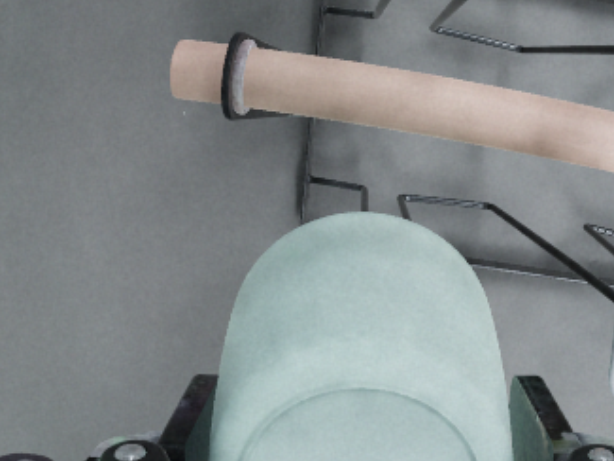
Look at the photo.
Prompt: Estimate how far from the lens the black cup holder at pixel x=308, y=87 is. Report lengths in cm. Reply in plain English.
Response: 15.4 centimetres from the camera.

Prompt: The green cup at pixel x=382, y=416: less than 30 centimetres from camera? Return a boolean.
Response: True

Prompt: Along the viewing direction, how far away is pixel x=465, y=161 in cm? Reply in plain English.
Response: 33.0 centimetres or so.

